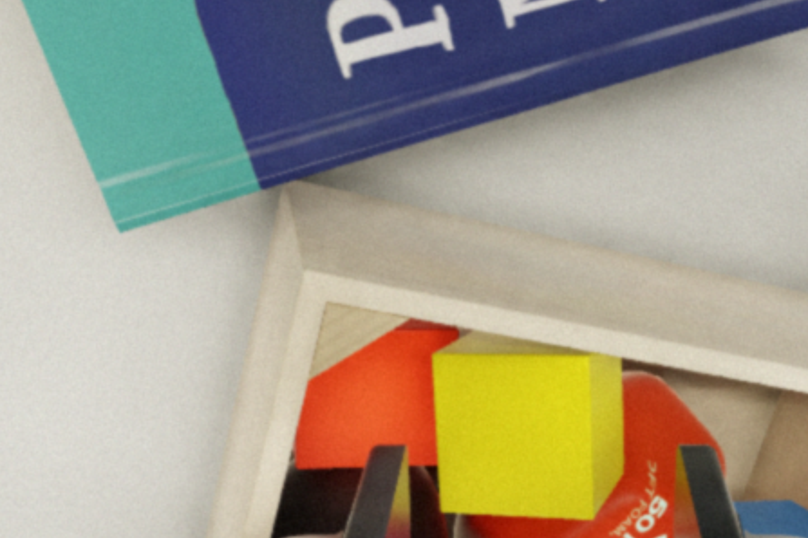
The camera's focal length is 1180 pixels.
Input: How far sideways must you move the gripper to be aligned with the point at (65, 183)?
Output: Relative to the jaws, the side-to-side position of the point at (65, 183) is 9.4 cm to the left.
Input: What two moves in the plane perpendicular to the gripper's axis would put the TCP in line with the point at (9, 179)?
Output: Aligning the claw with the point at (9, 179) in the tool frame takes 10.4 cm to the left and 4.7 cm up.
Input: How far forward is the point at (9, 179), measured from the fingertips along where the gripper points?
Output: Counting only the direction the gripper points, the point at (9, 179) is ahead of the jaw tips by 4.0 cm.
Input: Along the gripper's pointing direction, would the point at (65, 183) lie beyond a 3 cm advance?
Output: Yes
